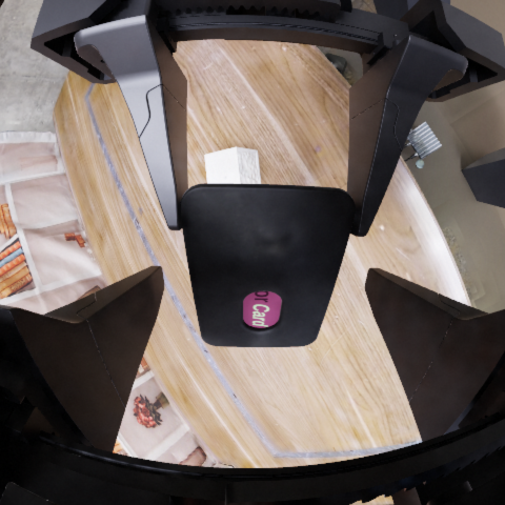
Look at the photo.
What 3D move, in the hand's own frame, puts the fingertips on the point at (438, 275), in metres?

You'd move 0.218 metres to the right, 0.081 metres down and 0.142 metres forward.

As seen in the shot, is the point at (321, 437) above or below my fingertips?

The point at (321, 437) appears below the fingertips in the shot.

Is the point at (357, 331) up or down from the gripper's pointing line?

To aim directly at the point at (357, 331), the end effector must shift, in its own frame, down.

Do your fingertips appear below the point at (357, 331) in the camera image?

No.

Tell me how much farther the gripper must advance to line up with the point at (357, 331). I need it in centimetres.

Estimated 17.6 centimetres.

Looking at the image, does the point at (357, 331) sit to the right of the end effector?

Yes

